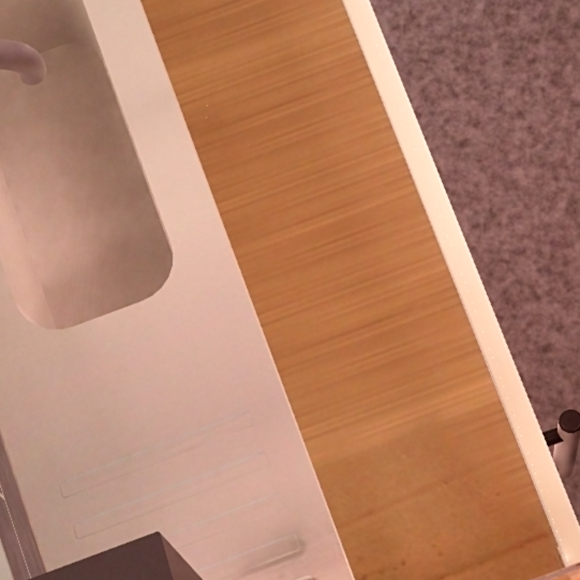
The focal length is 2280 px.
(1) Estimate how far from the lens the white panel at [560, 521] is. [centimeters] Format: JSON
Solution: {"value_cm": 106}
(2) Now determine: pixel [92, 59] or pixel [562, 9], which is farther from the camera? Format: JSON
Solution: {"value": "pixel [562, 9]"}
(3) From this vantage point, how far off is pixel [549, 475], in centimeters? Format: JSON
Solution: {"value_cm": 106}
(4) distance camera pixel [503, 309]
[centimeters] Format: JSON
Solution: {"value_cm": 158}
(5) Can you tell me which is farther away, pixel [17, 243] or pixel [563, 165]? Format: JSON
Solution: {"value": "pixel [563, 165]"}
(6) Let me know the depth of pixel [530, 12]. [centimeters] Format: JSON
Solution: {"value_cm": 164}
